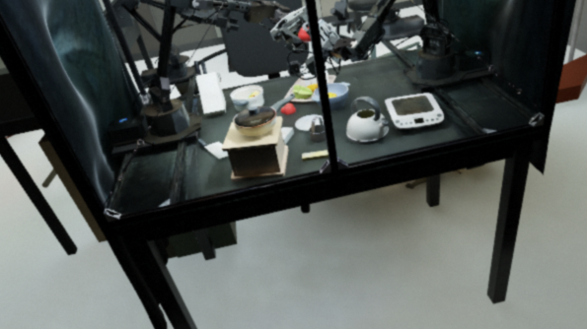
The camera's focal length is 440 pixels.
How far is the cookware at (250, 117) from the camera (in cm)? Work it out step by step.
Actual size ~ 11.6 cm
Edge pixels: (234, 117), (275, 117)
Size in pixels = 275 - 234 = 41 px
Depth = focal length * actual size / size in pixels = 440 * 11.6 / 41 = 124.5 cm
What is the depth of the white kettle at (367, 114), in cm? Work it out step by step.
Actual size ~ 13.9 cm
Edge pixels: (367, 96), (367, 144)
Size in pixels = 144 - 96 = 48 px
Depth = focal length * actual size / size in pixels = 440 * 13.9 / 48 = 127.4 cm
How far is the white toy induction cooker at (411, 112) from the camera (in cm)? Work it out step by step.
Actual size ~ 15.4 cm
Edge pixels: (390, 116), (440, 108)
Size in pixels = sqrt((440 - 390)**2 + (116 - 108)**2) = 51 px
Depth = focal length * actual size / size in pixels = 440 * 15.4 / 51 = 132.9 cm
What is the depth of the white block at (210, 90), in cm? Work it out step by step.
Actual size ~ 14.3 cm
Edge pixels: (207, 74), (215, 114)
Size in pixels = sqrt((215 - 207)**2 + (114 - 74)**2) = 41 px
Depth = focal length * actual size / size in pixels = 440 * 14.3 / 41 = 153.5 cm
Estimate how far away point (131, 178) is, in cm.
130.3
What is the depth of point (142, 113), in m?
1.641
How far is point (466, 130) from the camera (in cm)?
127.1
